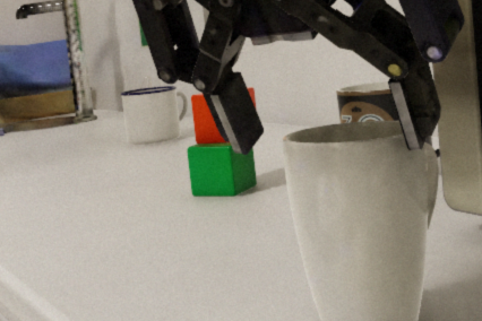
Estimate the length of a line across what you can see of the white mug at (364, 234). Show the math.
Actual size: about 6.4 cm
Edge pixels: (298, 243), (428, 227)
Size in pixels = sqrt((428 - 298)^2 + (243 - 227)^2) = 131 px
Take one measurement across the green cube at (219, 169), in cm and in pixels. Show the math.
Actual size: about 6.9 cm
Edge pixels: (189, 171), (255, 168)
Size in pixels = sqrt((255 - 189)^2 + (171 - 168)^2) = 66 px
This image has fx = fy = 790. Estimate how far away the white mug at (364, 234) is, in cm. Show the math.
Distance from the camera = focal length * actual size / size in pixels = 790 * 6.4 / 131 = 38.6 cm
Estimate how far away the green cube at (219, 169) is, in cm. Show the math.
Distance from the camera = focal length * actual size / size in pixels = 790 * 6.9 / 66 = 82.6 cm
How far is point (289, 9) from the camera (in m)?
0.32
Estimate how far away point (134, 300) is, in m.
0.49
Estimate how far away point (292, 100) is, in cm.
125.5
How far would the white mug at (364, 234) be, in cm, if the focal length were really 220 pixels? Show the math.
Distance from the camera = focal length * actual size / size in pixels = 220 * 6.4 / 131 = 10.7 cm
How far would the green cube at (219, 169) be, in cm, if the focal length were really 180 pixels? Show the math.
Distance from the camera = focal length * actual size / size in pixels = 180 * 6.9 / 66 = 18.8 cm
